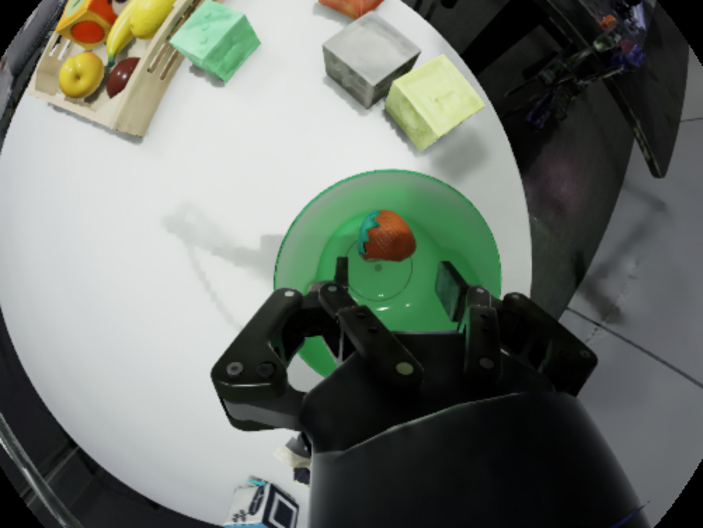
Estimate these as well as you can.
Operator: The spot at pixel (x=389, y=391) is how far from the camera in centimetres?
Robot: 7.1cm
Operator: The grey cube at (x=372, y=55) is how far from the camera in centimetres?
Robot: 16.5cm
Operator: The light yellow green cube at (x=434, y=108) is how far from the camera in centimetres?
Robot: 17.6cm
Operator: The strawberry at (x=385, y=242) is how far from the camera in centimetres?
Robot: 20.1cm
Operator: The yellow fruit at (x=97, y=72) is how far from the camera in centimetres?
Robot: 16.8cm
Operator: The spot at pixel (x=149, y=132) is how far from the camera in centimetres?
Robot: 21.7cm
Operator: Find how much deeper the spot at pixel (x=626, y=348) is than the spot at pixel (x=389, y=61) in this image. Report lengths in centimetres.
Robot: 48.6cm
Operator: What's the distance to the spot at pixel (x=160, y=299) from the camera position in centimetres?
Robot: 25.4cm
